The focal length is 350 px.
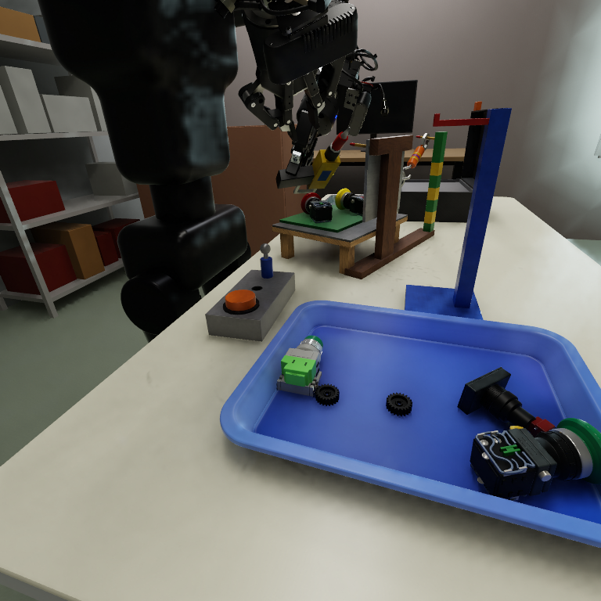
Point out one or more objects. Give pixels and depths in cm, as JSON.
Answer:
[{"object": "black switch", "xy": [505, 410], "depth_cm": 27.3}, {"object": "green push button", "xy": [507, 453], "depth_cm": 22.3}, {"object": "green plate", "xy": [343, 216], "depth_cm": 65.3}, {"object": "brown wooden structure", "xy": [386, 149], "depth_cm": 51.5}, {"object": "blue stand", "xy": [490, 152], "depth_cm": 35.8}, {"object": "control box", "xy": [247, 311], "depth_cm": 40.7}]

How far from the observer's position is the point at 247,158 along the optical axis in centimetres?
204.1

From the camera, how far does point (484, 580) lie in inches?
7.50

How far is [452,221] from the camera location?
84.7 centimetres

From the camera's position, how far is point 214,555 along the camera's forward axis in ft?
0.68

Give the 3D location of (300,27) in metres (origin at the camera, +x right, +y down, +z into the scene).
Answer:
(0.000, -0.221, 0.281)

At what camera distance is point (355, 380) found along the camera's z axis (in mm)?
337

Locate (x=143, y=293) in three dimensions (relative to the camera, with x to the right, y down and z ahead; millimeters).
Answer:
(-291, -14, 644)

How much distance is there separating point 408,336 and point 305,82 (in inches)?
12.78

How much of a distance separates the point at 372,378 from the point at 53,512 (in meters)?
0.27

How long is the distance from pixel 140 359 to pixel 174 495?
184mm

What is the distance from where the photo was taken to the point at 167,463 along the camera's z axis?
0.26 m

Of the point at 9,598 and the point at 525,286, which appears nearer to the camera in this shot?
the point at 525,286

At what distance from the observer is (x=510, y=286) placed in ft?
1.71

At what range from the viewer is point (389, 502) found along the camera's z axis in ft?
0.76

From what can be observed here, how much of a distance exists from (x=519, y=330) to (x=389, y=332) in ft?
0.43

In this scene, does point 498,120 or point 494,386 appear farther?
point 498,120

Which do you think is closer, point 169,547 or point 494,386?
point 169,547
